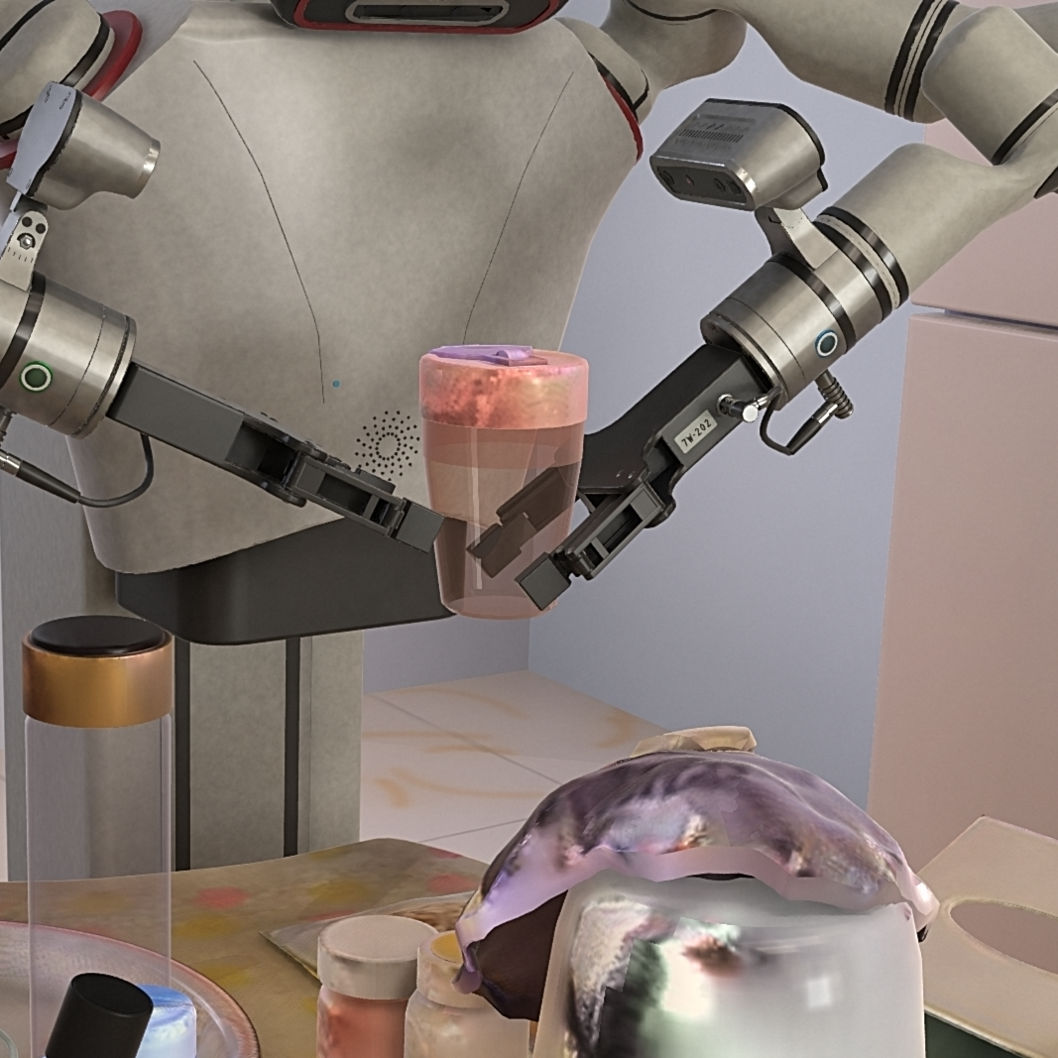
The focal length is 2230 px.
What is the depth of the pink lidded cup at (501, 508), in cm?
104.5
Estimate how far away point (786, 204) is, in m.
0.993
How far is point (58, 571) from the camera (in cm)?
135.2
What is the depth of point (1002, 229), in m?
2.395
